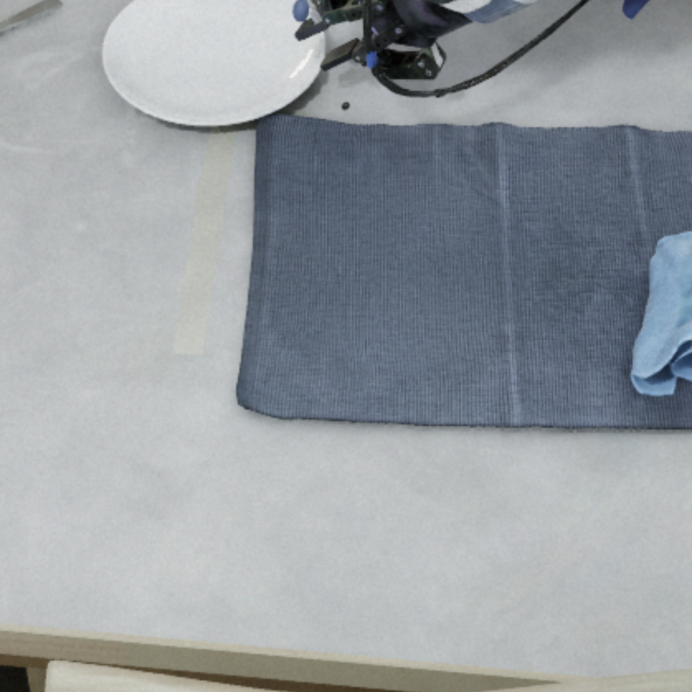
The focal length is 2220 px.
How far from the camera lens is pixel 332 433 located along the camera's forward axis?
1695mm

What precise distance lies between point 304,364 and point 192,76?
34.4cm

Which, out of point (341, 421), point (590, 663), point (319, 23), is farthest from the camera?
point (319, 23)

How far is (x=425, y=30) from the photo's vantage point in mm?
1780

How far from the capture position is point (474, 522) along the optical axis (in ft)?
5.38

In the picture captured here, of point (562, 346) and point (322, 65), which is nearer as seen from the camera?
point (562, 346)

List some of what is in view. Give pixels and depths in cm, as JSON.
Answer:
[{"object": "white plate", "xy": [230, 52], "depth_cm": 196.7}, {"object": "dark blue table mat", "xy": [448, 317], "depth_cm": 176.7}]

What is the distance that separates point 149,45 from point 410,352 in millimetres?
420

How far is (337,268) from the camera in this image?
5.914ft

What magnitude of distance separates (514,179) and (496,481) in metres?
0.32

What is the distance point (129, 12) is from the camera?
1980mm

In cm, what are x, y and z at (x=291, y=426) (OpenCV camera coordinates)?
(-4.2, 6.2, 169.9)

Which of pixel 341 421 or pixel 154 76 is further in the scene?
pixel 154 76

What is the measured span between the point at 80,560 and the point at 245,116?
0.46 meters

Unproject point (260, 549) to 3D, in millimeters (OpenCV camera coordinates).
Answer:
(-63, 148, 1624)

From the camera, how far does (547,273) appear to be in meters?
1.80

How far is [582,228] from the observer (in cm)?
183.1

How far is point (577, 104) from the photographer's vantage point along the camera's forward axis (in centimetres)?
193.3
